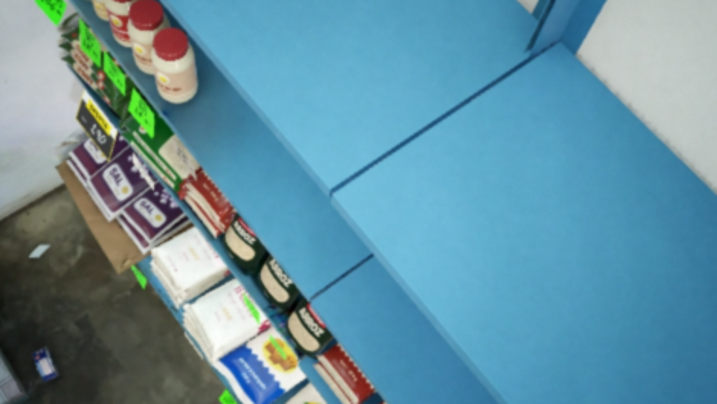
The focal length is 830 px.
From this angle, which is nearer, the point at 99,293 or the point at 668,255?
the point at 668,255

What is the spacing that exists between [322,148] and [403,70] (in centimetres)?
16.3

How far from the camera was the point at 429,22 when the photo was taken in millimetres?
1151

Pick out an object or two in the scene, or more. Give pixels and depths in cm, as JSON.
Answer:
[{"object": "sauce jar", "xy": [180, 61], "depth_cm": 143.3}, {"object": "cardboard sheet", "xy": [113, 240], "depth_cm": 226.7}]

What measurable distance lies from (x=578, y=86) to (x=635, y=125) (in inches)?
3.55

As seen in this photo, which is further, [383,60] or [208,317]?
[208,317]

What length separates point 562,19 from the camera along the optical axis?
43.60 inches

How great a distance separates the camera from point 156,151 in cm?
186.9

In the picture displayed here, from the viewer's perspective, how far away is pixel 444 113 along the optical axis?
1088mm

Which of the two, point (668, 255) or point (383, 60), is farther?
point (383, 60)

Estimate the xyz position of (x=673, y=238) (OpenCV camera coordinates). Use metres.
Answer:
(0.390, 0.045, 1.047)

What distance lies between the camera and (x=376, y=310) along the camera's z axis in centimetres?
139.9

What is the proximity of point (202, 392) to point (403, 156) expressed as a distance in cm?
146.1

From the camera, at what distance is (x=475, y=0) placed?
117.5 cm

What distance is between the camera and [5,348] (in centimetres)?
228.5

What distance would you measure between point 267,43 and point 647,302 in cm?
58.1

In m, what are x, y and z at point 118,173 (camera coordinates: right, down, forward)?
(-0.664, -0.080, 2.284)

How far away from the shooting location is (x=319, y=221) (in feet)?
4.793
